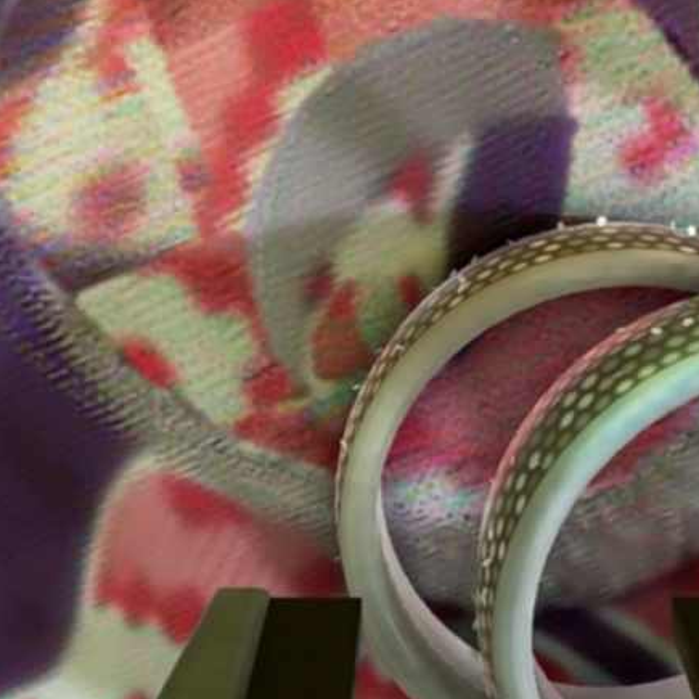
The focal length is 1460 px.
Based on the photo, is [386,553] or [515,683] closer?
[515,683]

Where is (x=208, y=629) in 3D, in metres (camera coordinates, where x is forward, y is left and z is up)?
(0.112, 0.011, -0.021)

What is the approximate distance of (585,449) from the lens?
14.1 centimetres

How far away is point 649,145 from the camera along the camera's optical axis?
0.169 meters

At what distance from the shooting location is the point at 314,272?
6.90 inches

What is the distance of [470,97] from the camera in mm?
169

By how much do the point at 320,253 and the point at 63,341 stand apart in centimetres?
3.3

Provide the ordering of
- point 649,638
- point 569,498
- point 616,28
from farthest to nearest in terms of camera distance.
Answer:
point 649,638
point 616,28
point 569,498

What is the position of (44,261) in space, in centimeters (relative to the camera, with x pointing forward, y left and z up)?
(17.6, 3.6, 1.1)

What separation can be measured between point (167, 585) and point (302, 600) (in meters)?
0.073

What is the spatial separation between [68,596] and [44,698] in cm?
1.5

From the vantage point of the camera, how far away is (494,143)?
170 millimetres

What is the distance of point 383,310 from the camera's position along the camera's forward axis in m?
0.176

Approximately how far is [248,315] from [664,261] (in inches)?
2.03

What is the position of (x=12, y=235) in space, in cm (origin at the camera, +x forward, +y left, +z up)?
(17.6, 4.0, 1.4)

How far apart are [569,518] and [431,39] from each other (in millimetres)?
62

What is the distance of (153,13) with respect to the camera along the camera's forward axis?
168 millimetres

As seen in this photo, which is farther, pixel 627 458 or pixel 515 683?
pixel 627 458

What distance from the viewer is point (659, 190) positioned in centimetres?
17.1

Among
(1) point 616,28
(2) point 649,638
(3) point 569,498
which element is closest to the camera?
(3) point 569,498

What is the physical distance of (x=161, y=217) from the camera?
174mm
